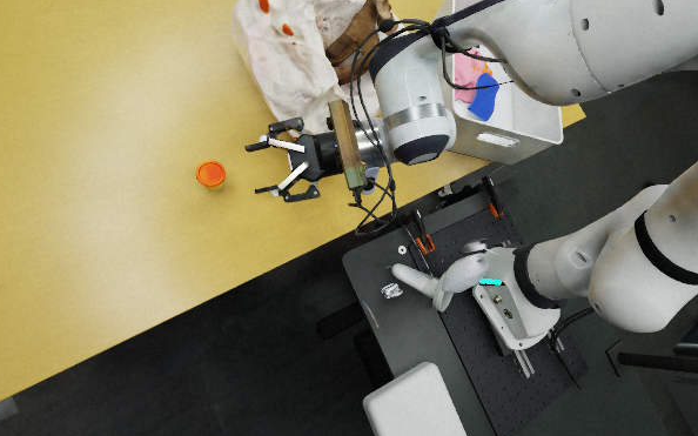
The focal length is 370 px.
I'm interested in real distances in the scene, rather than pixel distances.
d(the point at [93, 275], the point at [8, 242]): 5.1 inches
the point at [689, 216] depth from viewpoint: 15.5 inches
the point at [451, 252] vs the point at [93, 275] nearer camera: the point at [93, 275]
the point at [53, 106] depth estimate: 27.5 inches
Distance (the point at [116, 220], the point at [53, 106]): 9.3 inches
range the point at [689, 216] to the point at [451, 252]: 19.2 inches
